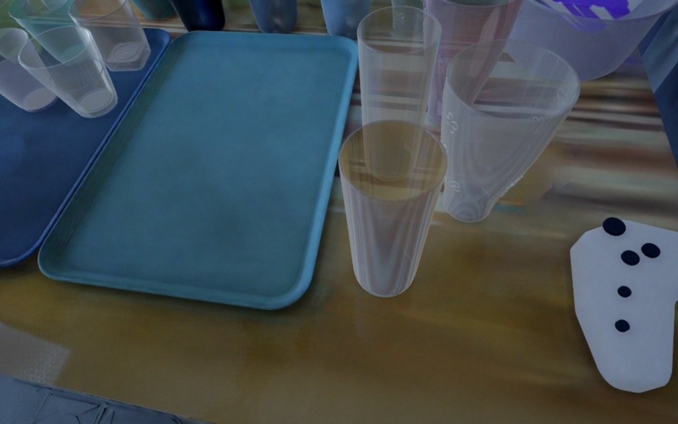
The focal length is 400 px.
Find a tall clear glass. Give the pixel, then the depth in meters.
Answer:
(516, 118), 0.322 meters

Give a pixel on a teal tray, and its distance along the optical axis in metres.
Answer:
[231,174], 0.419 metres

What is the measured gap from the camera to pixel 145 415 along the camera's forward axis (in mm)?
753

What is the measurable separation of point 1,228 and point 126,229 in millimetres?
132

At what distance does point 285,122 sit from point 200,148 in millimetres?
99

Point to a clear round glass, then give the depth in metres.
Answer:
[74, 73], 0.422 metres

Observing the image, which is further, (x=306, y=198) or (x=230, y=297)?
(x=306, y=198)

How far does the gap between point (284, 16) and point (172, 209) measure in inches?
12.06

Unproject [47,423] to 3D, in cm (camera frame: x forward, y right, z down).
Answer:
(75.6, -55.6, 40.2)

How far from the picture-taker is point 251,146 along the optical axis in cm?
43.9

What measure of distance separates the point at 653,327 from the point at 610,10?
309 millimetres

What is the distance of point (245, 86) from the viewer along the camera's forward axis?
1.627 feet

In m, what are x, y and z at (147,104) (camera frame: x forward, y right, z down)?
(0.485, -0.234, -0.132)

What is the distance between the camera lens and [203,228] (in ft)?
1.261

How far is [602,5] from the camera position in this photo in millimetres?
396

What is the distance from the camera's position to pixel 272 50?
0.533m

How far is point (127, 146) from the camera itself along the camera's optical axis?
1.483 feet

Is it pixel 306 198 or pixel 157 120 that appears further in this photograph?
pixel 157 120

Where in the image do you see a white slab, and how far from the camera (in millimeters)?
(623, 350), 267 millimeters

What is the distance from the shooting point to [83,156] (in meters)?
0.448

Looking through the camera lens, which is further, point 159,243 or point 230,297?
point 159,243
